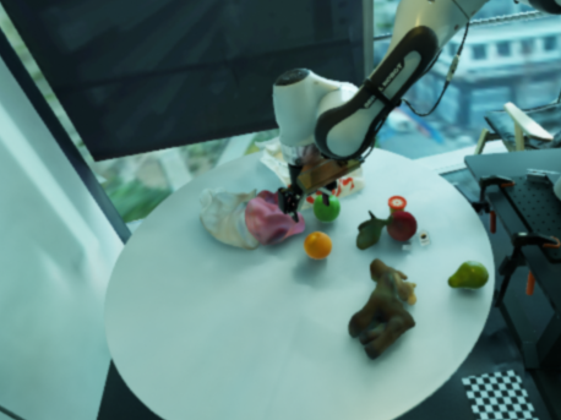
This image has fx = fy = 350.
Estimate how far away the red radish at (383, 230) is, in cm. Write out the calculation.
Actual span ≈ 14.8 cm
Opposite edges: (358, 230), (416, 230)
Apparent span = 416 - 358 = 58 px
Distance from the camera = focal length × actual span / apparent span = 350 × 14.8 / 58 = 89.3 cm
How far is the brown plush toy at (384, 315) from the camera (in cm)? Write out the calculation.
Actual span ≈ 18.9 cm
Opposite edges: (370, 357), (400, 271)
Apparent span = √((400 - 370)² + (357 - 271)²) = 91 px
Distance from the camera = focal length × actual span / apparent span = 350 × 18.9 / 91 = 72.7 cm
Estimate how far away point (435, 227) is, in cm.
96.8
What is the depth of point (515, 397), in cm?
131.2
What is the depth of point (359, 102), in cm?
57.6
